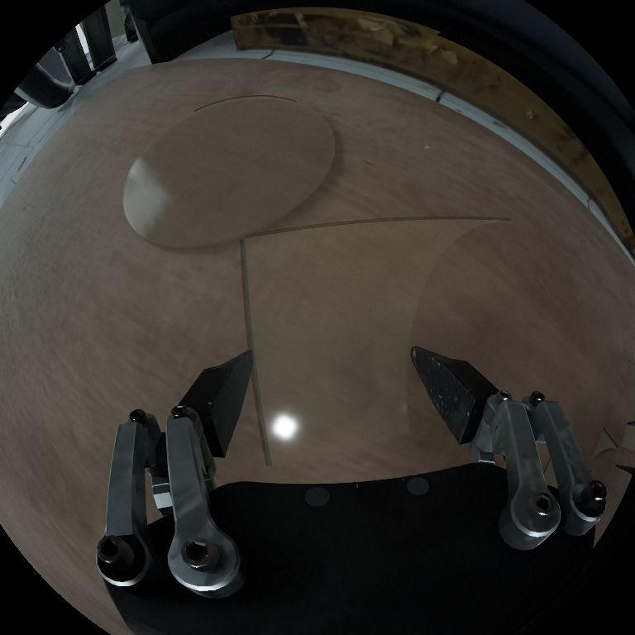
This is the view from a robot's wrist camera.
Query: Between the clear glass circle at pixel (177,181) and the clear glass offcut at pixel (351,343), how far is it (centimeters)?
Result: 21.5
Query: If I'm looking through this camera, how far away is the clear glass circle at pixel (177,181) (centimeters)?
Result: 19.7
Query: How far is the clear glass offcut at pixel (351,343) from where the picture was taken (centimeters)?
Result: 12.8
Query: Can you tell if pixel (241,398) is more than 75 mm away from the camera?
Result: Yes.
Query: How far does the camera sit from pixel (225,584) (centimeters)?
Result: 1.9
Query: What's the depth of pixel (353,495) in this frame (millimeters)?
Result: 40
